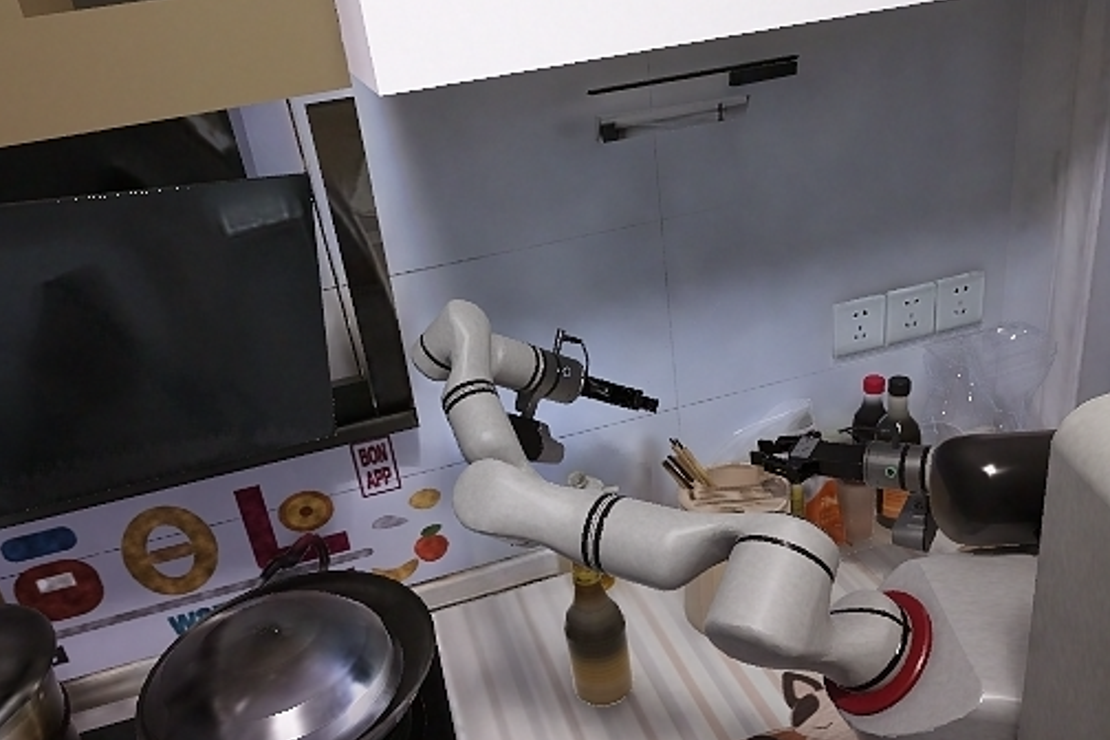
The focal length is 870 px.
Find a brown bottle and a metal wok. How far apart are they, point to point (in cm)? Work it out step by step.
Brown bottle: pixel (606, 648), depth ≈ 108.8 cm
Metal wok: pixel (415, 635), depth ≈ 111.6 cm
Gap in the image plane ≈ 24.4 cm
Depth gap = 111.6 − 108.8 = 2.8 cm
Total distance = √(gap in the image plane² + depth gap²) = √(24.4² + 2.8²) = 24.6 cm
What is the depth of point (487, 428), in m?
0.849
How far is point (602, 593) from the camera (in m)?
1.088
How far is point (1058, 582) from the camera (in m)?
0.498
